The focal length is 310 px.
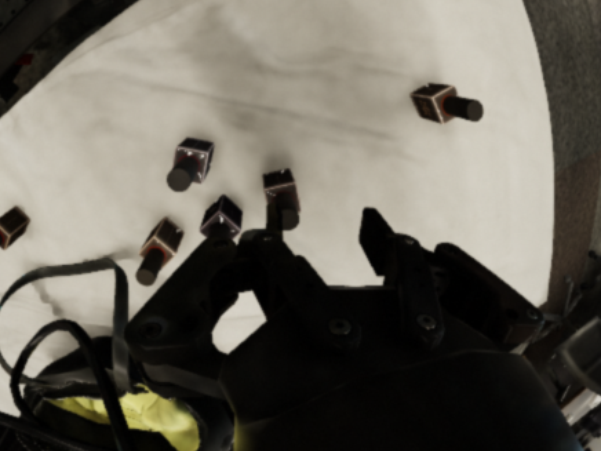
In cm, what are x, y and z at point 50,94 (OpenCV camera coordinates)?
(-23.0, -12.8, 20.9)

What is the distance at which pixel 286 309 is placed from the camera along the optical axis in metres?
0.090

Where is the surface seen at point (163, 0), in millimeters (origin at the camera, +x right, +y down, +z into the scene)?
(-108, -190, 197)

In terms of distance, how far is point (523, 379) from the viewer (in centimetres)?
3.9

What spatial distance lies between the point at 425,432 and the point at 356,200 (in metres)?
0.285

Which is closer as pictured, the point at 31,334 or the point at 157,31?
the point at 157,31

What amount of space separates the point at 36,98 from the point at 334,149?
0.967 feet

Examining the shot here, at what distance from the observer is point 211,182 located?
0.278 meters

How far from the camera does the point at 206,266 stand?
101mm

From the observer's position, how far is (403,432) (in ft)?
0.109

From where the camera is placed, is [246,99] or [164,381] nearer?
[164,381]

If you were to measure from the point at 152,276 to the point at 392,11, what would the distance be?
12.17 inches

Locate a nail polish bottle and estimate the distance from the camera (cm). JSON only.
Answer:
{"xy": [7, 224], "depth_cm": 22.6}

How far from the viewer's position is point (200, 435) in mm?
255

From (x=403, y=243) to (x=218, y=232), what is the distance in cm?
15.1

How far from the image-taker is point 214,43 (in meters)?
0.225

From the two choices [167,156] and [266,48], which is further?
[167,156]

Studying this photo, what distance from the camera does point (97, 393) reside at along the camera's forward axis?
0.294m
